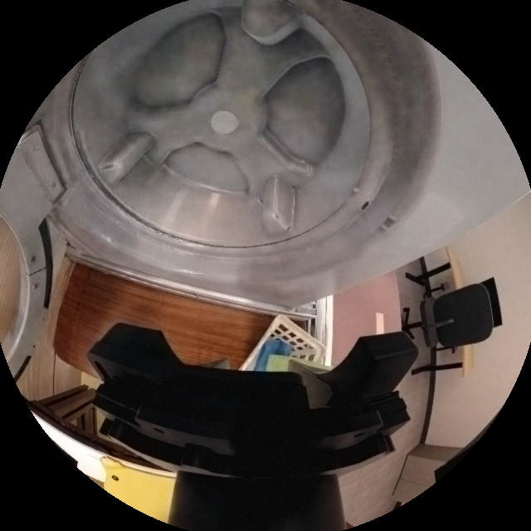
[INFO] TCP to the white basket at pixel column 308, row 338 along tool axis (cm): 10.4
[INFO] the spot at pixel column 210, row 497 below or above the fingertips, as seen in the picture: below
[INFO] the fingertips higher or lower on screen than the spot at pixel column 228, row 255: lower
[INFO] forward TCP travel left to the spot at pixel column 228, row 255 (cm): 10.0
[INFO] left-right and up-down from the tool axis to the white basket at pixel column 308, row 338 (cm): 7.1 to the right, 7.1 down
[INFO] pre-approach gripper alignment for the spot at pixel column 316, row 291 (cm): 6.5 to the right, 2.4 up
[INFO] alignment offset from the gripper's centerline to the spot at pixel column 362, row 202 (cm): 7.4 to the right, 12.8 up
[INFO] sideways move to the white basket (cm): 7.1 to the right
